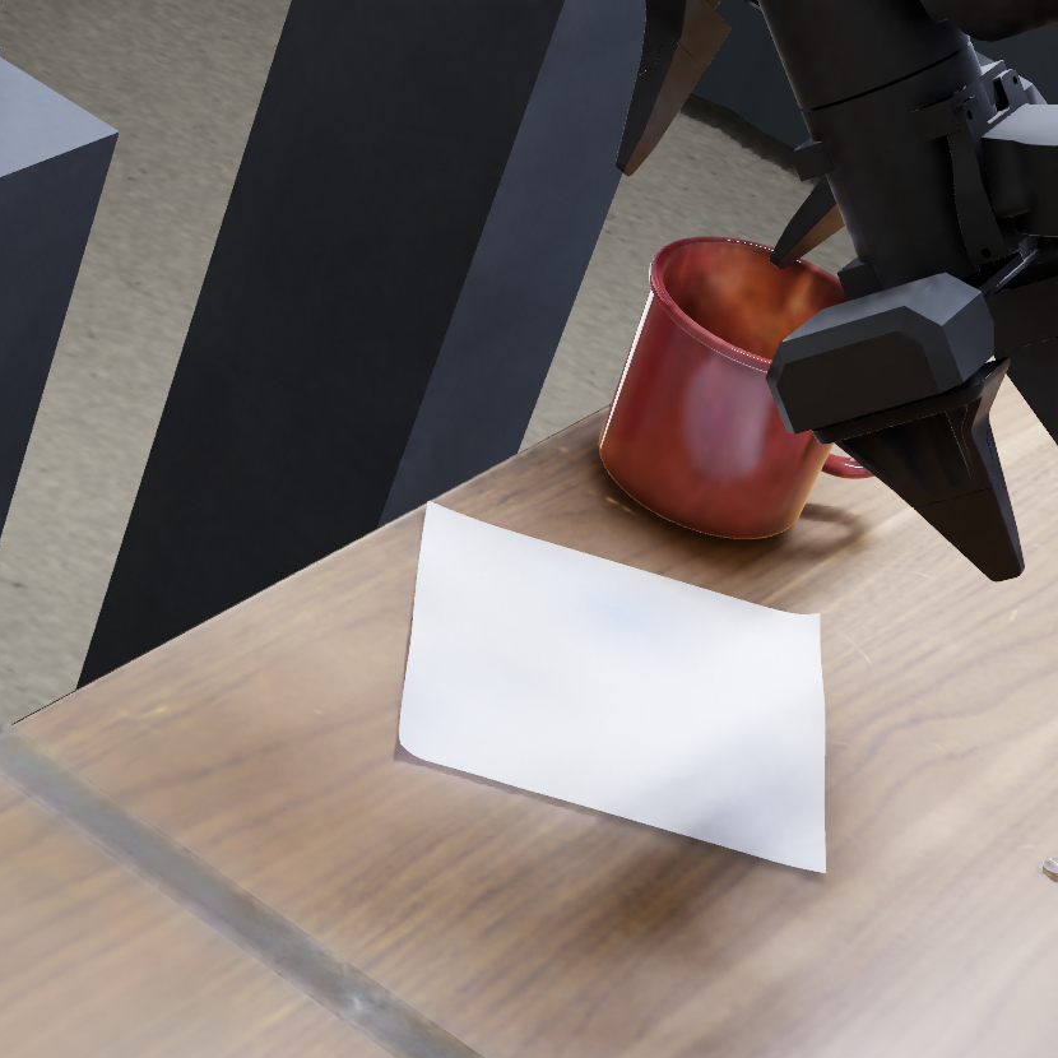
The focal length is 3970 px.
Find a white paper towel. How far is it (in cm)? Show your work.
Location: (509, 641)
Edge pixels: (413, 626), (824, 745)
Span in the image = sqrt((824 - 413)^2 + (745 - 626)^2) = 428 px
Real span: about 14.7 cm
Distance from the camera = focal length * real span / span in the image = 3970 * 14.7 / 428 = 136.4 cm
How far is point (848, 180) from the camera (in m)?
1.238
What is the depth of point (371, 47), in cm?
194.5
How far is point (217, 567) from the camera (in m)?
2.112
